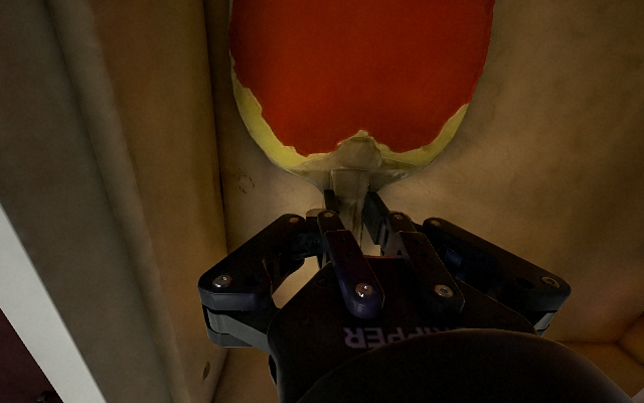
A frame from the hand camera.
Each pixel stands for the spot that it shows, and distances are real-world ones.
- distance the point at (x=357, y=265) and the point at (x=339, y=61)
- approx 116 millimetres
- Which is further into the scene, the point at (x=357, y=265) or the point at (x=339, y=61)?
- The point at (x=339, y=61) sits farther back.
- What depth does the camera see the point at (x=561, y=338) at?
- 293 millimetres from the camera.
